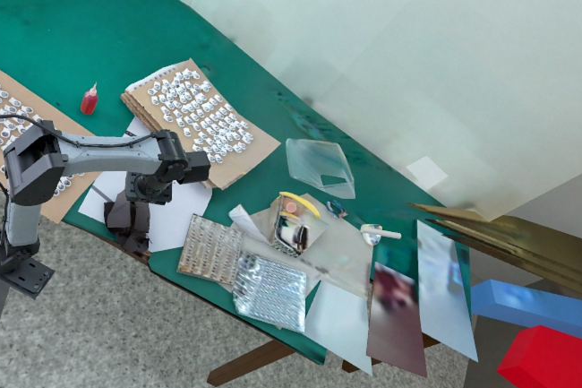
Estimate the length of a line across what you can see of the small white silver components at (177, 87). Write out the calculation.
True size: about 14.9 cm
Opposite edges: (162, 80), (205, 100)
Apparent size = sqrt((205 - 162)^2 + (100 - 80)^2) = 47 px
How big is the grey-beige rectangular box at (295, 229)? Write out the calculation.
True size: about 19.3 cm
Opposite edges: (270, 204), (310, 244)
Apparent size = sqrt((310 - 270)^2 + (244 - 204)^2) = 57 px
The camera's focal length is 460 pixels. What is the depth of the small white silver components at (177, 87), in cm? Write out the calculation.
Distance from the camera = focal length * true size / apparent size = 460 * 14.9 / 47 = 145.8 cm
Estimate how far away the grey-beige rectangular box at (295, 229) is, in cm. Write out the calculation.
Distance from the camera = focal length * true size / apparent size = 460 * 19.3 / 57 = 155.8 cm
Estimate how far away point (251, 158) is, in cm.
146.6
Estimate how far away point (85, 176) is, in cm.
126.6
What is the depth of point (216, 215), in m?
1.44
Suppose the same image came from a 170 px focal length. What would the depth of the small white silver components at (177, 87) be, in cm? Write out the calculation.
Distance from the camera = focal length * true size / apparent size = 170 * 14.9 / 47 = 53.9 cm
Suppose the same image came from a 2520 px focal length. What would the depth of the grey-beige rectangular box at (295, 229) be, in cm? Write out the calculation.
Distance from the camera = focal length * true size / apparent size = 2520 * 19.3 / 57 = 853.3 cm
